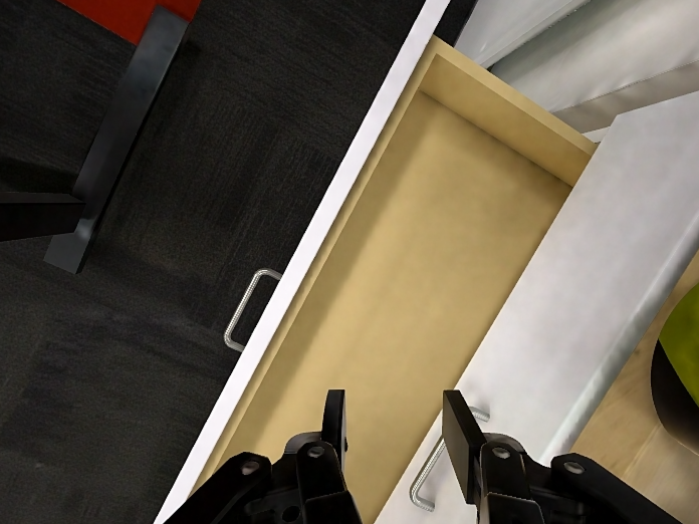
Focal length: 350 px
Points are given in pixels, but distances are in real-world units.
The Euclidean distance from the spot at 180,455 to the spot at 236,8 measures 129.4 centimetres.
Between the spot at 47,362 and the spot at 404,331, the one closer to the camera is the spot at 404,331.
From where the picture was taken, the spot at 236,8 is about 92.2 centimetres away.
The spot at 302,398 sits 49.8 centimetres from the camera.
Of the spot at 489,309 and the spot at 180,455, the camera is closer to the spot at 489,309.
